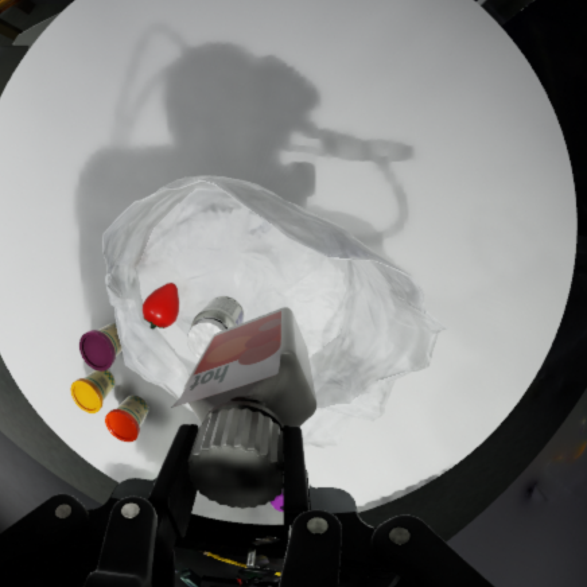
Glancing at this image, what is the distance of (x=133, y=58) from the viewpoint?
273 mm

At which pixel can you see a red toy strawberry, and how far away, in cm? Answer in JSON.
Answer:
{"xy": [159, 300], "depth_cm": 30.6}

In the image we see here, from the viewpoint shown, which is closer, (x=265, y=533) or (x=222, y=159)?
(x=222, y=159)

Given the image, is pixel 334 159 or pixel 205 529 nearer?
pixel 334 159

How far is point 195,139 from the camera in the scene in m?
0.304

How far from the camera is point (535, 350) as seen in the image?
1.218ft

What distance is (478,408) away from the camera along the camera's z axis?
39.1cm

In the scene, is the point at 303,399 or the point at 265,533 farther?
the point at 265,533

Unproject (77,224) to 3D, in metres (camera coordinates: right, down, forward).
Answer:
(-0.277, -0.094, 0.320)

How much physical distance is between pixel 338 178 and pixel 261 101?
12.4 cm

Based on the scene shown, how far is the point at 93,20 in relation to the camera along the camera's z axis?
0.248 meters

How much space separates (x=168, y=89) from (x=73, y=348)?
0.372 meters

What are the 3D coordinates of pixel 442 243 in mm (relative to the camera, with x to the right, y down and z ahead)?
(178, -62, 335)

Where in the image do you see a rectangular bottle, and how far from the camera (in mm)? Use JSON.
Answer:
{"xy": [279, 376], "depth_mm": 114}

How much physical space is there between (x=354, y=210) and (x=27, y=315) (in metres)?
0.493

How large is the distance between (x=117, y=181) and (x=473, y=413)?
592 millimetres

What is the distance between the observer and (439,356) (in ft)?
1.206

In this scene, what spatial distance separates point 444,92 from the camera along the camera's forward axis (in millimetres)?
291

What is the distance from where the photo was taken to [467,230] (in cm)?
33.1
